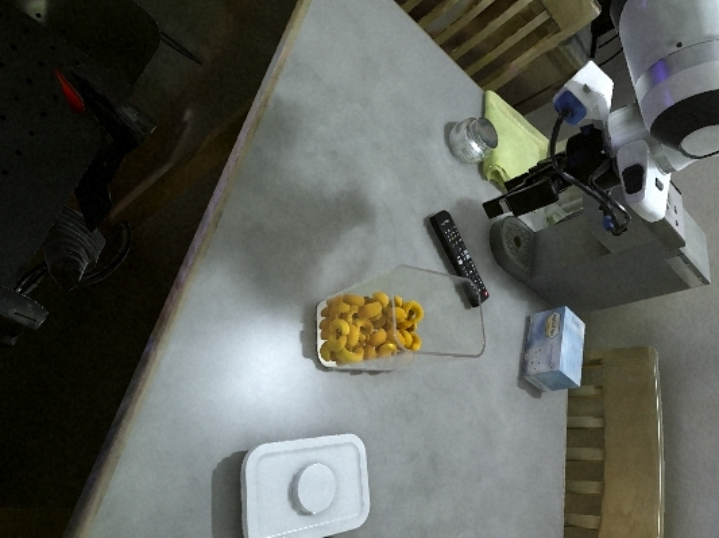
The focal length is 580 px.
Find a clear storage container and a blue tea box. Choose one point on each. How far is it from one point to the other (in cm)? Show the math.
Clear storage container: pixel (343, 324), depth ≈ 69.2 cm
Blue tea box: pixel (565, 340), depth ≈ 102.1 cm
Difference in the image plane ≈ 34.8 cm
Depth difference = 102.1 − 69.2 = 32.9 cm
Distance = √(difference in the image plane² + depth difference²) = √(34.8² + 32.9²) = 47.9 cm
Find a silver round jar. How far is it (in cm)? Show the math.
Location: (462, 150)
Edges: (458, 122), (478, 162)
Apparent size = √((478 − 458)² + (162 − 122)²) = 45 px
Actual size ≈ 8.1 cm
Depth = focal length × actual size / apparent size = 580 × 8.1 / 45 = 104.4 cm
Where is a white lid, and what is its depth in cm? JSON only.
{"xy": [297, 504], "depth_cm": 62.0}
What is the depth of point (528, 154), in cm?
120.8
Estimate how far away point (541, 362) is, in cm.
101.6
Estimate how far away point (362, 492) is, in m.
0.684
